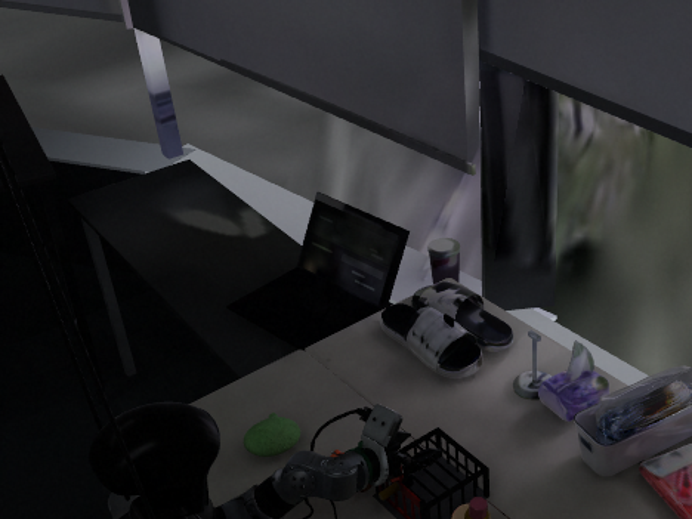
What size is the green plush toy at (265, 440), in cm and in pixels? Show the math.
Actual size ~ 9.8 cm
Opposite edges: (249, 452), (295, 421)
Size in the image = sqrt((295 - 249)**2 + (452 - 421)**2) = 55 px
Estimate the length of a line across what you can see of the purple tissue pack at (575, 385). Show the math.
Actual size ~ 11.8 cm
Opposite edges: (554, 412), (594, 364)
Size in the image = sqrt((594 - 554)**2 + (412 - 364)**2) = 62 px
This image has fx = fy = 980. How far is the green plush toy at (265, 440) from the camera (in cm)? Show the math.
Distance = focal length * actual size / size in the image = 980 * 9.8 / 55 = 174.6 cm
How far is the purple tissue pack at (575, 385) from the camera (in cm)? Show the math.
Distance = focal length * actual size / size in the image = 980 * 11.8 / 62 = 186.5 cm
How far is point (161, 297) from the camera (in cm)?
250.0
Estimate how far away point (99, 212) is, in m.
2.885
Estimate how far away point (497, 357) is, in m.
2.017
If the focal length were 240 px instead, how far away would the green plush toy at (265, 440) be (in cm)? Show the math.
Distance = focal length * actual size / size in the image = 240 * 9.8 / 55 = 42.8 cm
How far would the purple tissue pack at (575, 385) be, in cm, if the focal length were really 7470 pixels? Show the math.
Distance = focal length * actual size / size in the image = 7470 * 11.8 / 62 = 1421.7 cm
